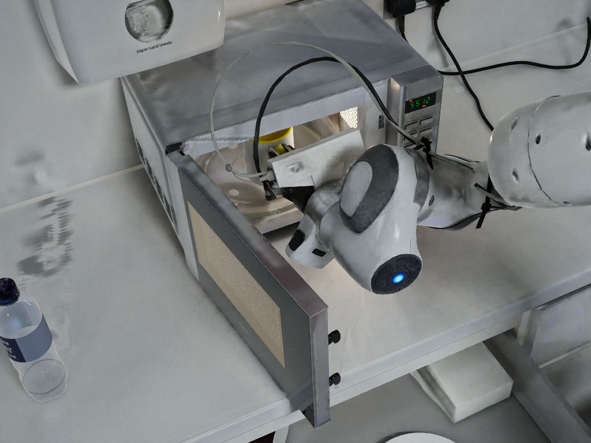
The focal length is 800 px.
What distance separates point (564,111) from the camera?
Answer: It's 0.73 metres away.
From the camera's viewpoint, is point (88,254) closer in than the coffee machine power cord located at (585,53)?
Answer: Yes
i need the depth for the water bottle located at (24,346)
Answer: Estimated at 1.03 metres.
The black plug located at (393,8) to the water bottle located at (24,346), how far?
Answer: The distance is about 0.88 metres.
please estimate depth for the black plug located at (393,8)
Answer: The black plug located at (393,8) sits about 1.47 metres away.
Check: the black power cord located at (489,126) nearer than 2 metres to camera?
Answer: Yes
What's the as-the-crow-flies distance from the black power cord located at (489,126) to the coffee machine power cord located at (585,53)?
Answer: ~0.27 metres
